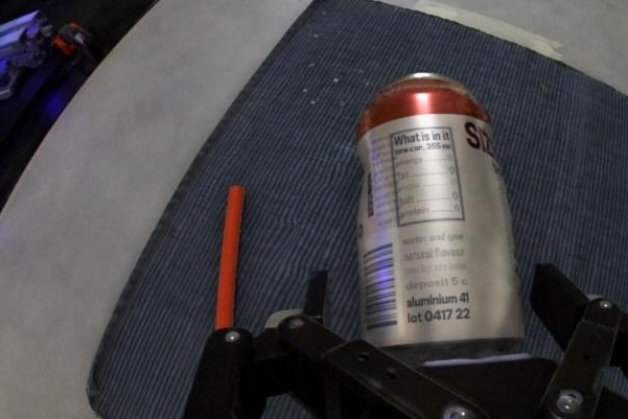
Left or right: where is the red orange tube at (230, 224) relative to the jaws?
left
What's the left-right separation from the fingertips to the spot at (229, 12)? I need it in metres.
left 0.133m
Question for the scene: gripper goes 0.014m ahead in its facing direction — is the red orange tube at (230, 224) still beyond it? Answer yes or no.
yes
Quick one: lateral offset from the jaws to the spot at (587, 249)? I need it in metres.
right 0.096m
Estimate the left/right move needed to align the gripper with the spot at (619, 148). I need it in metres.
right 0.142m
Would the gripper still be short of the spot at (619, 148) after advancing 0.032m in the direction it points? Answer yes or no.
yes
For pointing straight at the red orange tube at (230, 224), is the needed shift up or down in the camera frame?
up
